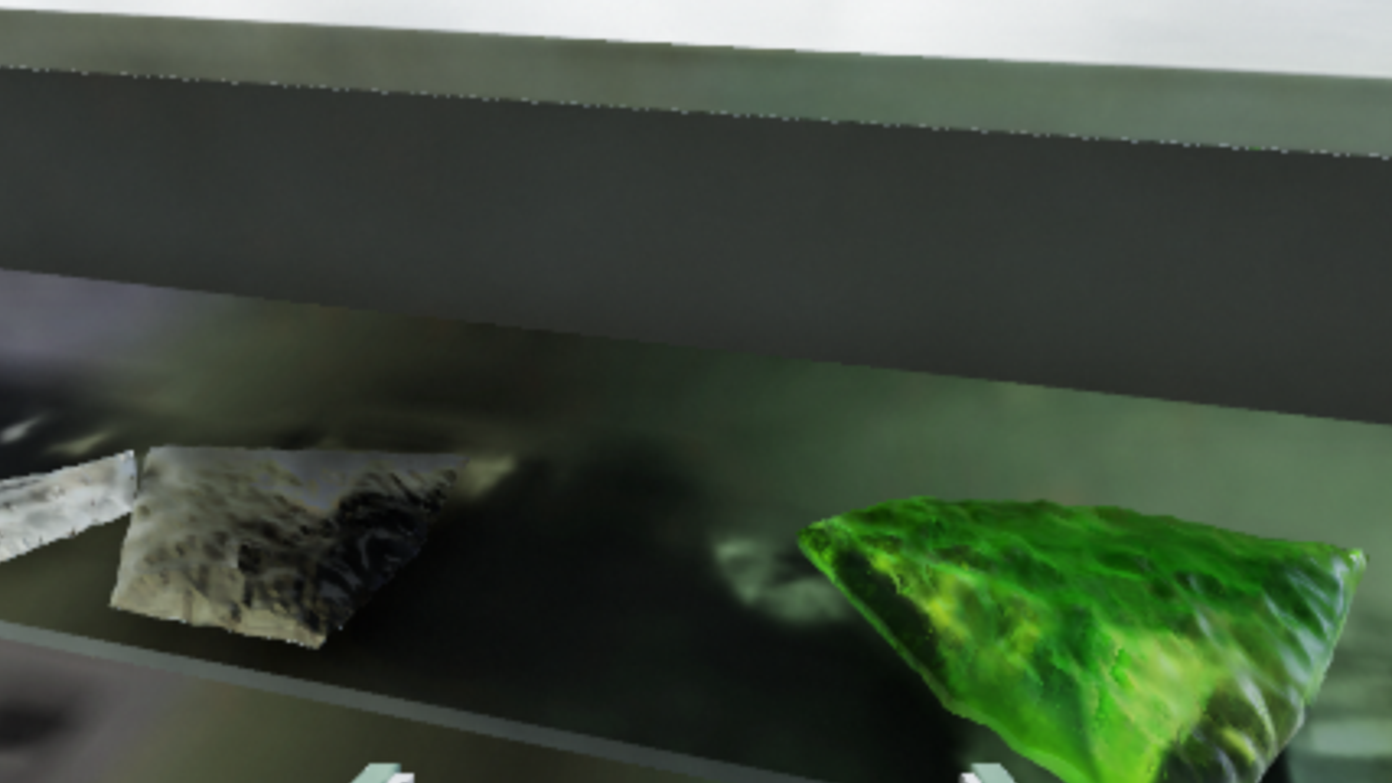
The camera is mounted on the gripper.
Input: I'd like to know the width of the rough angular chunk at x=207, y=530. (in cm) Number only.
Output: 16.9
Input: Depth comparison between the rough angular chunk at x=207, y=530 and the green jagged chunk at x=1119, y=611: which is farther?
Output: rough angular chunk
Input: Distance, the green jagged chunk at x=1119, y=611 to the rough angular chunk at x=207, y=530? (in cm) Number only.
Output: 46.7
